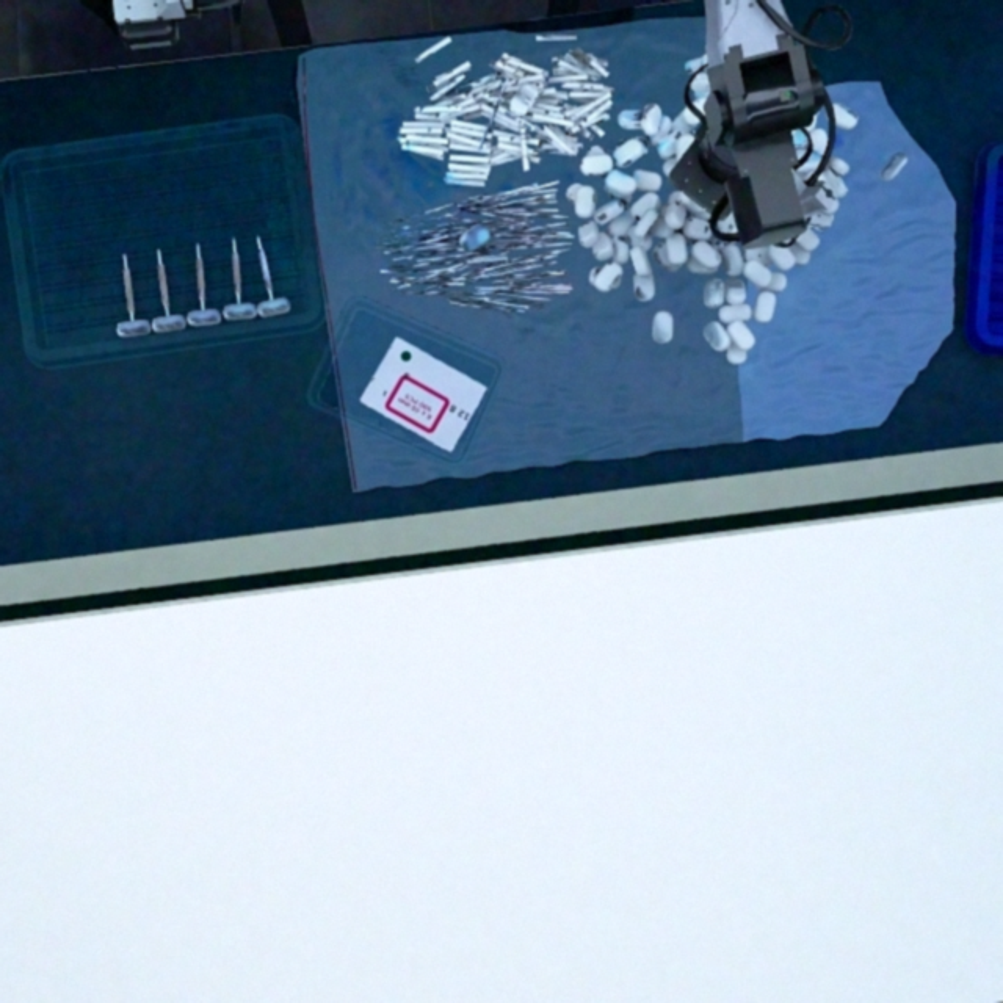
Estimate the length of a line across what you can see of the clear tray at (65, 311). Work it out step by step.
Real size ≈ 30.2 cm
Edge pixels: (12, 262), (314, 219)
Size in pixels = √((314 − 12)² + (262 − 219)²) = 305 px
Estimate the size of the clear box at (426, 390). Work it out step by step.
Real size ≈ 17.5 cm
Edge pixels: (326, 347), (487, 417)
Size in pixels = √((487 − 326)² + (417 − 347)²) = 176 px
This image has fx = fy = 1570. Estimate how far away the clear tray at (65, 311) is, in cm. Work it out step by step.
Distance from the camera = focal length × real size / size in pixels = 1570 × 30.2 / 305 = 155.5 cm
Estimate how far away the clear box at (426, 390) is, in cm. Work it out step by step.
Distance from the camera = focal length × real size / size in pixels = 1570 × 17.5 / 176 = 156.1 cm
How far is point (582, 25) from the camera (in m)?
1.607
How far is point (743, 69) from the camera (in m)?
1.247
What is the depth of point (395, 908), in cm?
112.7
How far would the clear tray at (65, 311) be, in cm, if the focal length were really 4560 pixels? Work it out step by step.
Distance from the camera = focal length × real size / size in pixels = 4560 × 30.2 / 305 = 451.5 cm
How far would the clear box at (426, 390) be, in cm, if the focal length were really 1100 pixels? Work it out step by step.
Distance from the camera = focal length × real size / size in pixels = 1100 × 17.5 / 176 = 109.4 cm
